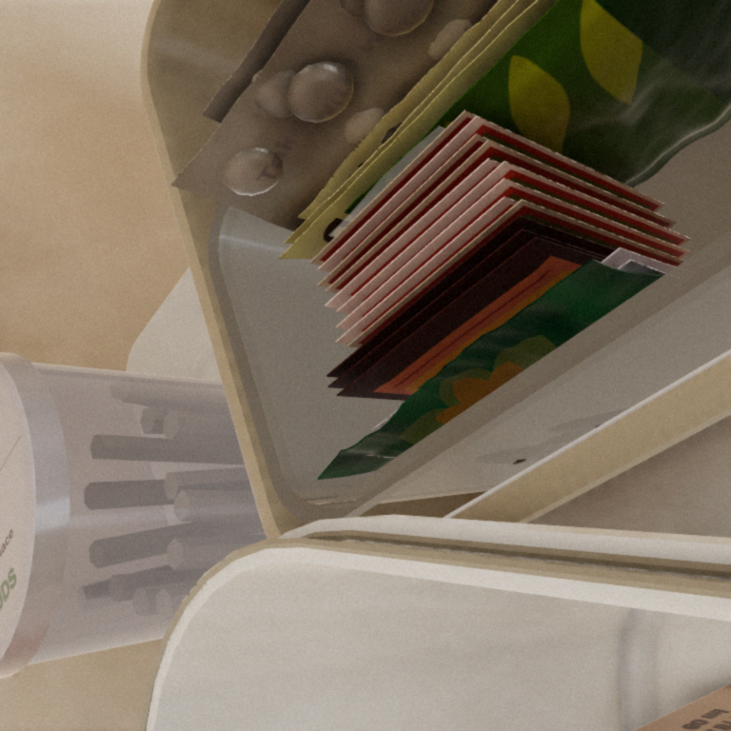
[request] depth check: pixel (565, 336) vs pixel (673, 63), which is farther
[A] pixel (565, 336)
[B] pixel (673, 63)
[reply] B
[request] Of pixel (475, 117) and pixel (379, 554), which has the smaller depth?
[A] pixel (379, 554)
[B] pixel (475, 117)
[reply] A
[request] Say how far pixel (400, 419) is from pixel (565, 336).
[A] 17 mm
[B] 32 mm
[C] 115 mm
[D] 61 mm
[reply] B
[request] Guess how far pixel (400, 419) is from the lens.
[A] 654 mm
[B] 148 mm
[C] 1373 mm
[D] 311 mm
[reply] B
